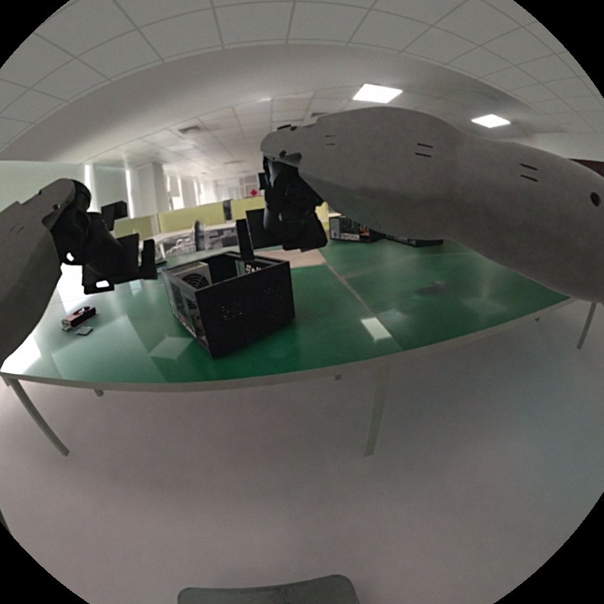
What's the spatial distance between pixel (136, 285) and the black computer case near (211, 289)? Answer: around 1.033m
How far from the camera would you say the graphics card near (77, 316) is? Answer: around 0.780m
Between the black computer case near (211, 289) and pixel (330, 232), which is at greater depth? Answer: pixel (330, 232)
